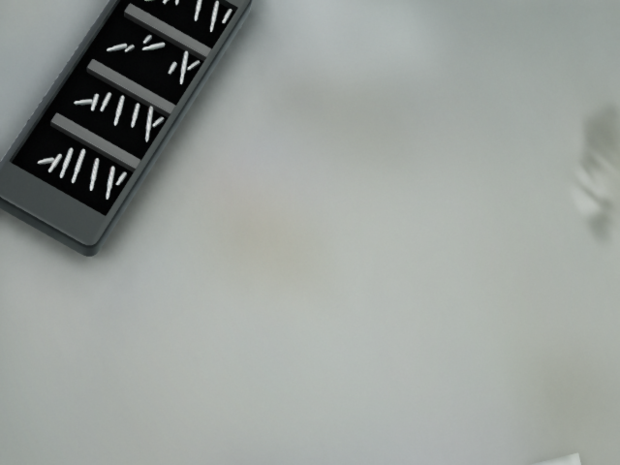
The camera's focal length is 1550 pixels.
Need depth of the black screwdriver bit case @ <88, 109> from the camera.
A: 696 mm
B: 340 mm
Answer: A
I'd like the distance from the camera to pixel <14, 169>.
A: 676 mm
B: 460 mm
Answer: A
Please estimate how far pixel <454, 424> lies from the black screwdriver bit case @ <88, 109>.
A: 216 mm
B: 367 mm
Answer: A
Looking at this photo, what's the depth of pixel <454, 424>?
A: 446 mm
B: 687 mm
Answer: B
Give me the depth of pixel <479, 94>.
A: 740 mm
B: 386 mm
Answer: A
